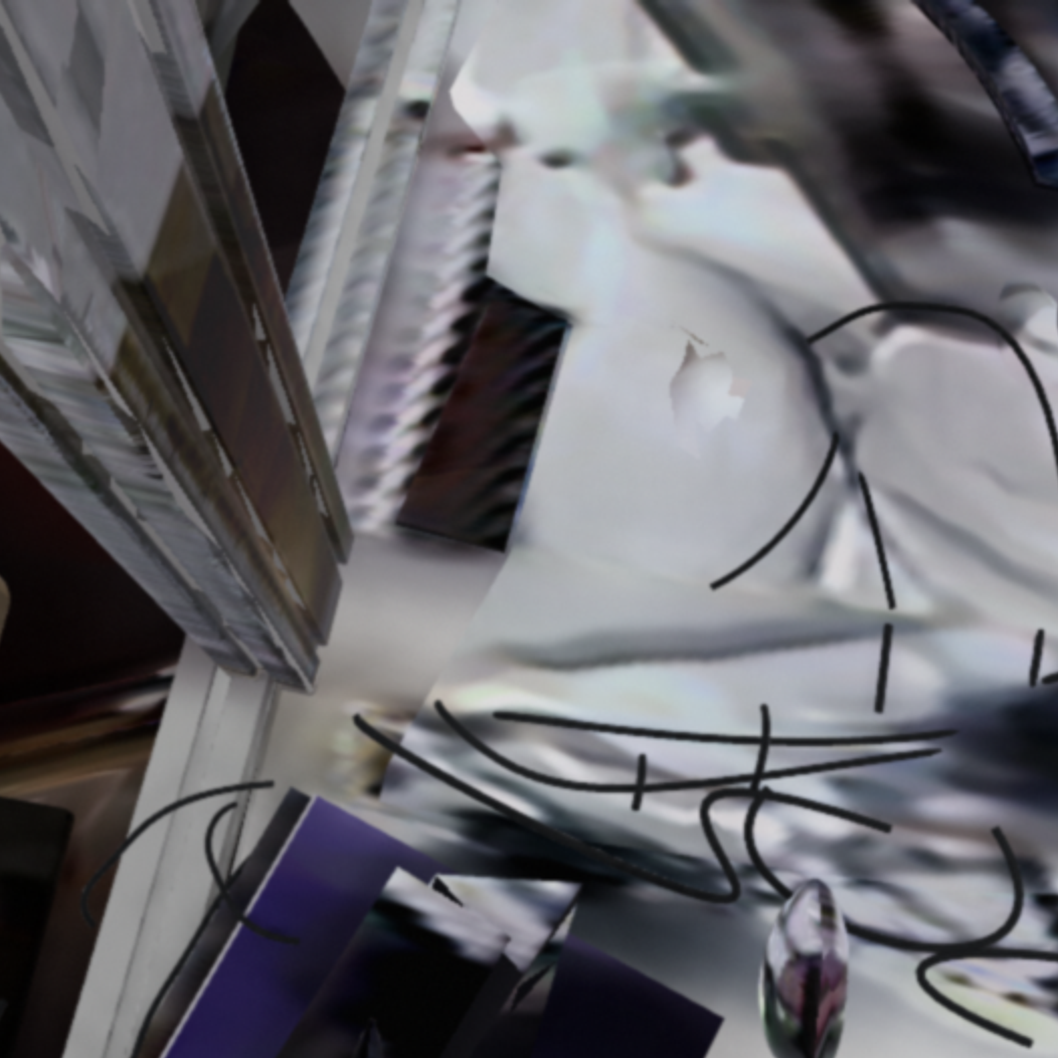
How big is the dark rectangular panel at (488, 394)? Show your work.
True size ~ 11.4 cm
Edges: (449, 538), (513, 306)
Apparent size = sqrt((513 - 449)**2 + (538 - 306)**2) = 241 px
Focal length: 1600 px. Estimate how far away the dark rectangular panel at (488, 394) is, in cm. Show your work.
Distance = focal length * true size / apparent size = 1600 * 11.4 / 241 = 75.7 cm
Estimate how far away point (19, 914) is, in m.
1.272
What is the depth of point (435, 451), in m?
0.711
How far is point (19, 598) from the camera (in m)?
1.360
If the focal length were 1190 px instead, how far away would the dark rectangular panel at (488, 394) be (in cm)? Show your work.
Distance = focal length * true size / apparent size = 1190 * 11.4 / 241 = 56.3 cm
